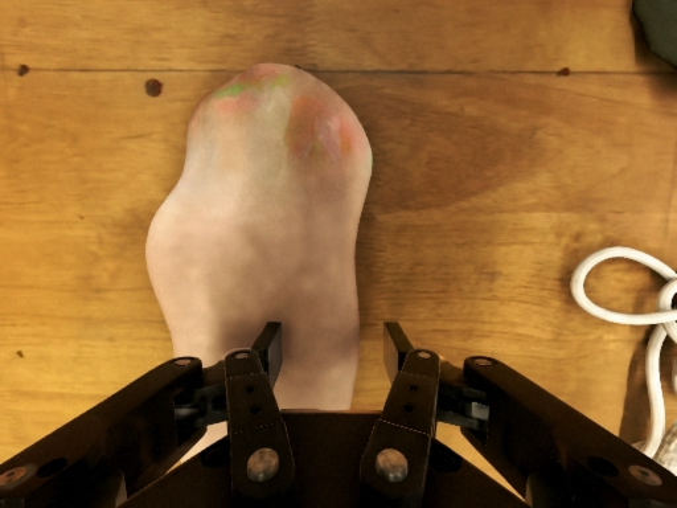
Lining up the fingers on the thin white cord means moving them 0.175 m right and 0.014 m up.
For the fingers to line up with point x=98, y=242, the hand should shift 0.137 m left.
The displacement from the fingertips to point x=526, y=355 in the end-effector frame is 0.118 m right, 0.023 m down and 0.026 m forward.
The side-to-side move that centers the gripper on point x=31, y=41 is 0.161 m left.
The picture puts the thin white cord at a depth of 0.167 m.
